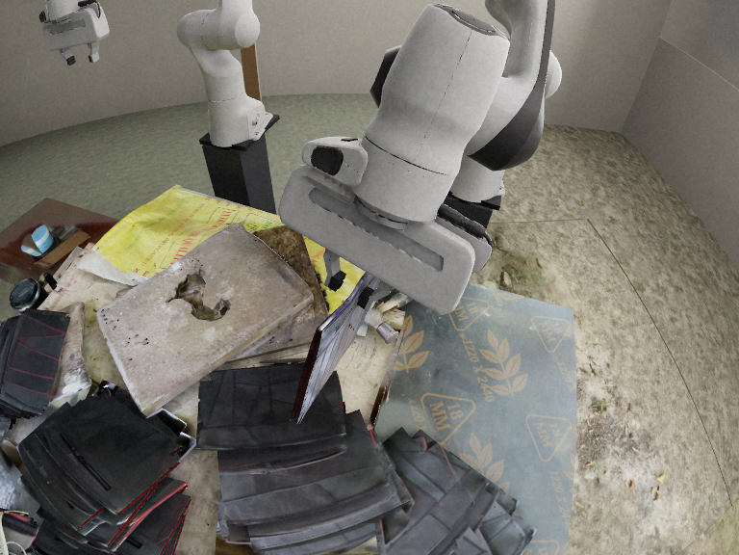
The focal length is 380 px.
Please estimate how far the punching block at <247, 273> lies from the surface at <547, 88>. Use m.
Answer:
0.674
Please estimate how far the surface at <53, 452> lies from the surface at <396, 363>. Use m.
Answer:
0.553
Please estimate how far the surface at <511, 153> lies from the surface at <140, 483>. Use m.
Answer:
0.583
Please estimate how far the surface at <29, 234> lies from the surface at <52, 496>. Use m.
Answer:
1.677
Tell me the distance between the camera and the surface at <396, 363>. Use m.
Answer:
0.594
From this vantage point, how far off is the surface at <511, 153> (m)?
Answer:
0.341
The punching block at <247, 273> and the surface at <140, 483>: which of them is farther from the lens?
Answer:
punching block at <247, 273>
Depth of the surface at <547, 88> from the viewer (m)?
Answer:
0.609
